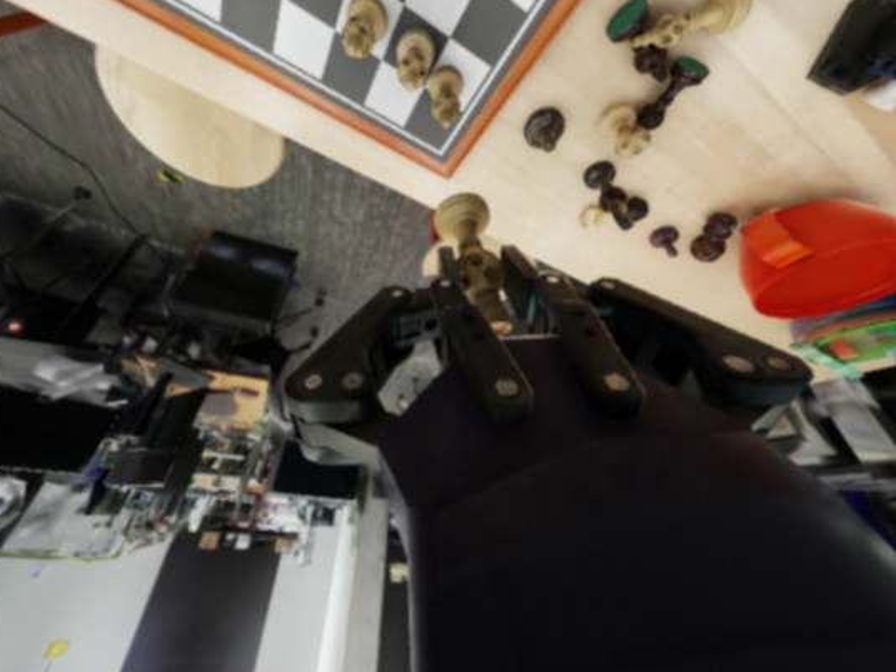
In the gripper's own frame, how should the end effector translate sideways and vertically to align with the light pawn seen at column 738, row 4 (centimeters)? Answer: 18.9 cm right, 12.8 cm up.
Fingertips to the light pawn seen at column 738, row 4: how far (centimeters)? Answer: 26.1 cm.
